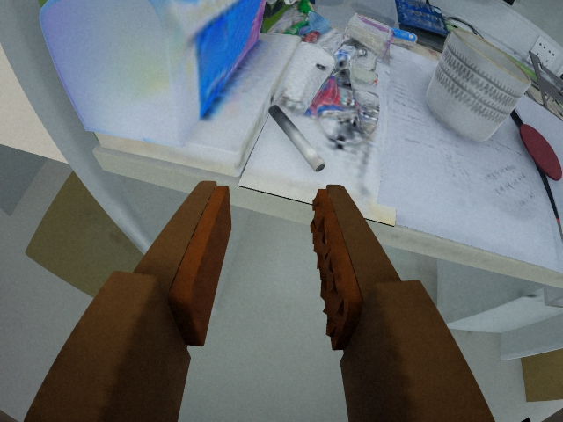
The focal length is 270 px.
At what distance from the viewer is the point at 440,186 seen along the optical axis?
17.6 centimetres

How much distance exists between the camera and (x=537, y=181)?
7.88 inches

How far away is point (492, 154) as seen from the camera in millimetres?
208

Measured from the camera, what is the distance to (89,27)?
8.3 centimetres

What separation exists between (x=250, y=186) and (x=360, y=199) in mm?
70

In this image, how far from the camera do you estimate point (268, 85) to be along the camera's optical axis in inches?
7.20

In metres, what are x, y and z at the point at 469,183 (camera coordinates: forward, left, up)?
(0.182, -0.155, 0.023)

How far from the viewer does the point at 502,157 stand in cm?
20.8

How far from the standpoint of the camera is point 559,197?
19.1 centimetres

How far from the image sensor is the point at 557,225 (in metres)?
0.172

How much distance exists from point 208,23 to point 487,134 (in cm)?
25.1

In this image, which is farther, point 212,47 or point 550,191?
point 550,191

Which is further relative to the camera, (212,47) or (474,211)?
(474,211)

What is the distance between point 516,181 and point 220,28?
0.947 ft

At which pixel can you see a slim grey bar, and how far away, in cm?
(319, 165), 16.4 cm

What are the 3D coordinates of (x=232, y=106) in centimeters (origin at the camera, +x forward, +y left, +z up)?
(16.7, 3.3, 7.0)

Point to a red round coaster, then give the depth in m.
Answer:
(544,156), 0.212 m

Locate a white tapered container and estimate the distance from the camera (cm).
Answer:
(319, 61), 22.6 cm

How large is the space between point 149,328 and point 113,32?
0.129 metres

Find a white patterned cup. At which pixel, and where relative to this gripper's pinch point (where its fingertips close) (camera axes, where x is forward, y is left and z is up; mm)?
[472, 92], offset (104, -164, 99)

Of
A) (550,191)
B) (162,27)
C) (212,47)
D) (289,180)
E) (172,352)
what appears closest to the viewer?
(172,352)
